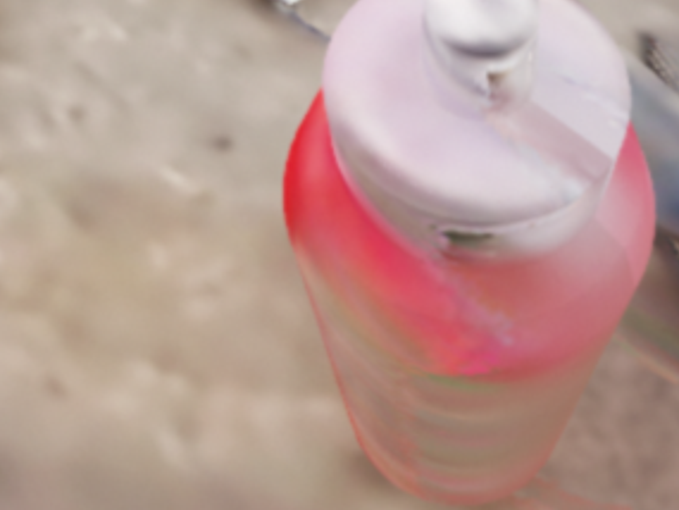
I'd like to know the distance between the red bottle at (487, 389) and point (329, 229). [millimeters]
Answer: Around 38 millimetres.
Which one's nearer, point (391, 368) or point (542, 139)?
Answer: Point (542, 139) is closer to the camera.
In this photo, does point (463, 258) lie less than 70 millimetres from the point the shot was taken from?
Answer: No
